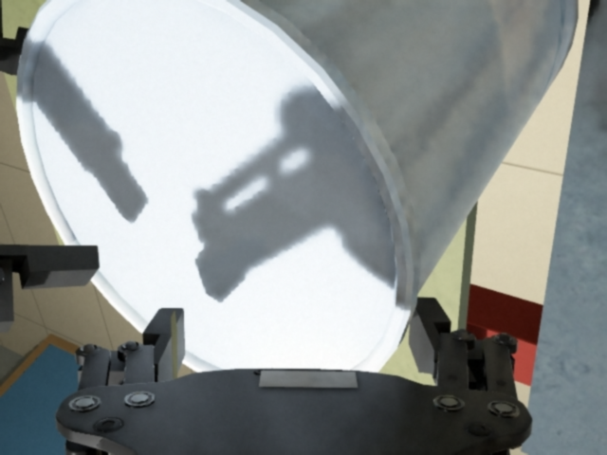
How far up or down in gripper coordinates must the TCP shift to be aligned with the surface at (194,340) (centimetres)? down 1.6 cm
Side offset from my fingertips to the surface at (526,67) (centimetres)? right 8.1 cm
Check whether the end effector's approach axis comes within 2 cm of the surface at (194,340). no
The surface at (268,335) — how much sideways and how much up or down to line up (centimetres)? left 0.9 cm / down 0.5 cm
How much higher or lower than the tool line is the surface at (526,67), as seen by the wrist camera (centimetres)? up 7.3 cm
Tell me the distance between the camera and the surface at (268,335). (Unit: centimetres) 20.8 cm
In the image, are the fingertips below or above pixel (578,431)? above
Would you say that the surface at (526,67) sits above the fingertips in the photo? yes
